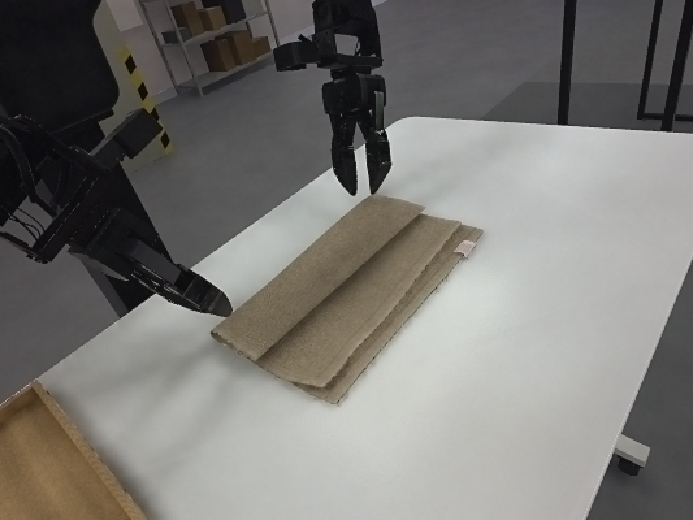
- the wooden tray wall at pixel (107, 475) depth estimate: 16.8 in
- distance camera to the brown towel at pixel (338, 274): 23.2 in
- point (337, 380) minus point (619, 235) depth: -3.5 in
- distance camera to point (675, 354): 52.4 in
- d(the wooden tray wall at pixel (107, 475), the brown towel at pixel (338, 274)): 12.6 in
